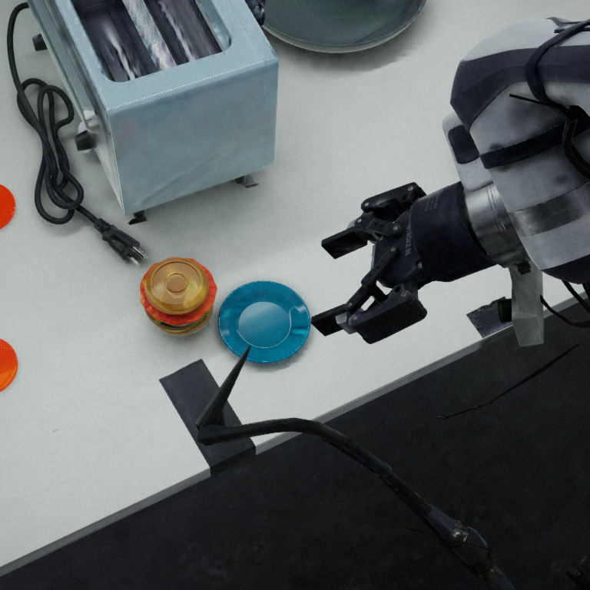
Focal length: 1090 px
What's the depth of the light blue toaster oven at 207,107 in this frame? Answer in m.
1.09
What's the camera depth reading for the burger bun at 172,279? Answer in m.
1.11
Could you tell me whether the burger bun at 172,279 would fit into a gap 0.1 m wide? Answer yes or no.
yes
What's the range from the camera to the small teal plate at 254,316? Answer in m.
1.16
